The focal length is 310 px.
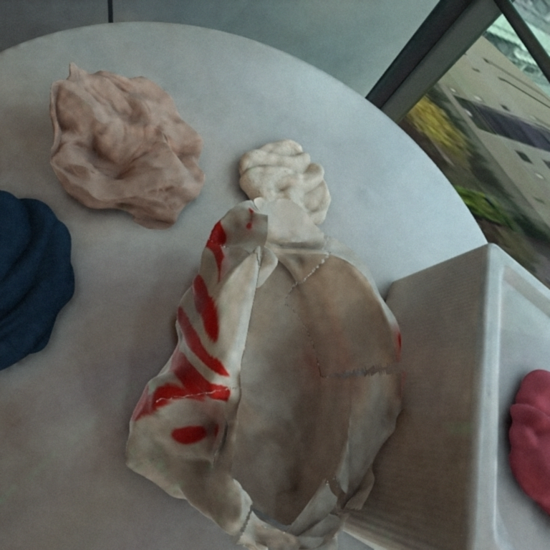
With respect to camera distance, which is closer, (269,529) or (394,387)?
(269,529)

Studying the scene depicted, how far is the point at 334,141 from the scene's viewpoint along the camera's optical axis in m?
0.624

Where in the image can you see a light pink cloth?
(102, 115)

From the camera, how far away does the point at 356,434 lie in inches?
12.65

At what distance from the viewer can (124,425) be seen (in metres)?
0.297

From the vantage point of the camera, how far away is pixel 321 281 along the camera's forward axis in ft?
1.197

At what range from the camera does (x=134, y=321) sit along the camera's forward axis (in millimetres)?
336

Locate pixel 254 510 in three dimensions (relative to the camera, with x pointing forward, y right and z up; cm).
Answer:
(31.6, -2.1, -24.4)

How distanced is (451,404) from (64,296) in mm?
392

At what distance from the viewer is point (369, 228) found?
56.6cm

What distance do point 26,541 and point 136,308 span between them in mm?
205

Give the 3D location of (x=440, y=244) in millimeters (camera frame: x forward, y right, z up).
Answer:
(644, 348, 64)

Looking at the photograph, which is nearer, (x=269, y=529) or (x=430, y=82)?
(x=269, y=529)

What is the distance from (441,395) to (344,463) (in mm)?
121

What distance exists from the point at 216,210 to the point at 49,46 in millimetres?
320

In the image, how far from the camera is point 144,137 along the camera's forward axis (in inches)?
14.33

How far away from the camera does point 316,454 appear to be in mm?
353
